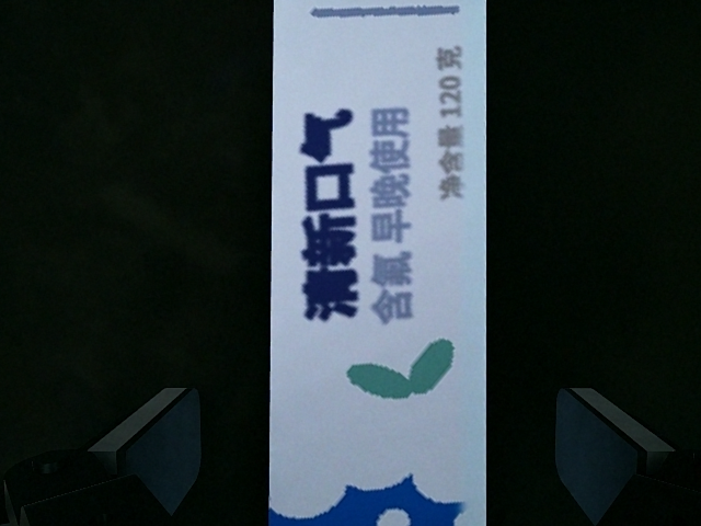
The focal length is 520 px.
Q1. The spot at pixel (47, 277) and the spot at pixel (346, 470): which is further from the camera?
A1. I think the spot at pixel (47, 277).

Q2. The spot at pixel (386, 2) and the spot at pixel (164, 174): which is further from the camera?
A2. I think the spot at pixel (164, 174).

Q3. The spot at pixel (15, 350) and the spot at pixel (583, 479): which is further from the camera?
A3. I think the spot at pixel (15, 350).

